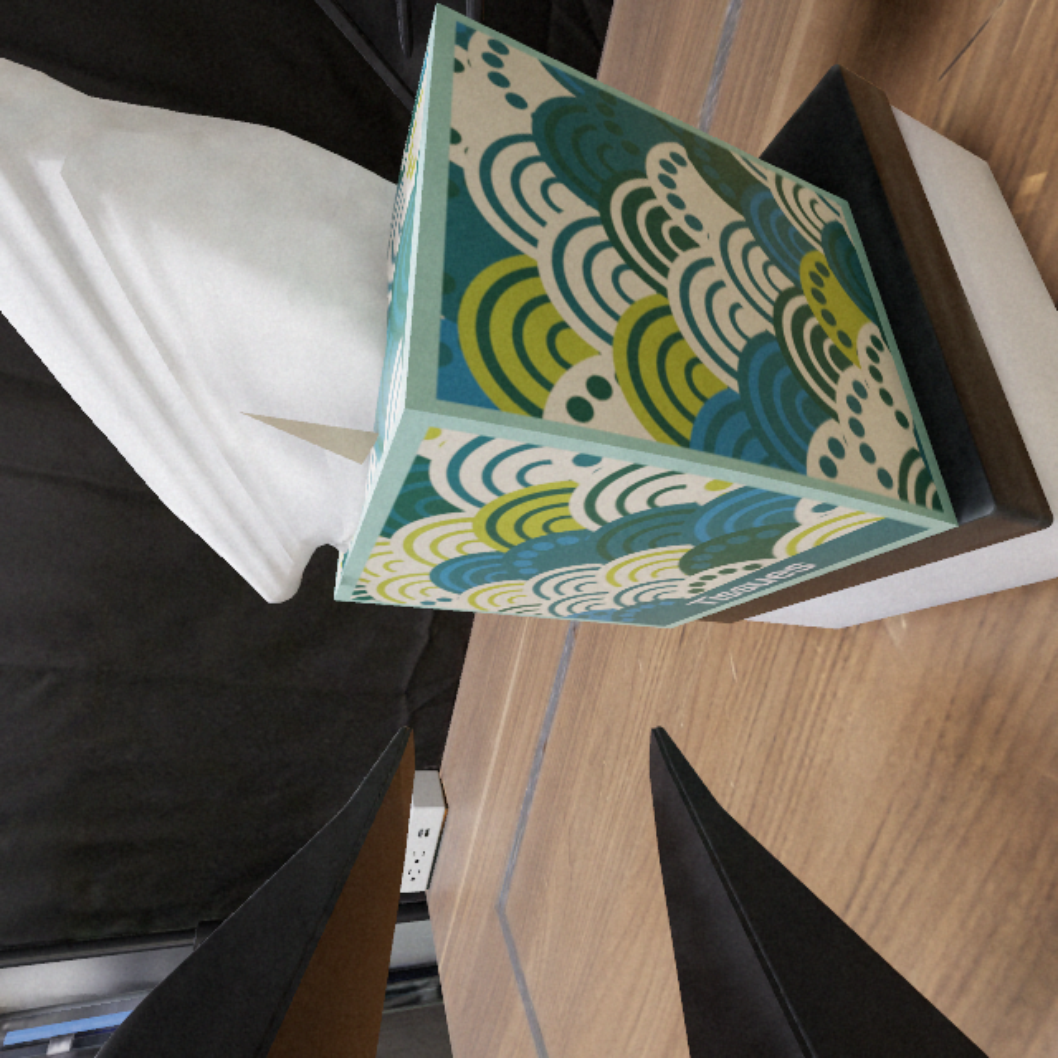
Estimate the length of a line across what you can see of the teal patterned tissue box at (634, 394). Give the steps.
Physical span ~ 14.8 cm
Edges: (528, 616), (750, 154)
Span in the image = sqrt((750 - 528)**2 + (616 - 154)**2) = 513 px
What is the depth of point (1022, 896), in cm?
17.7
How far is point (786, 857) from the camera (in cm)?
25.8
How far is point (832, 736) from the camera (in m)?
0.24
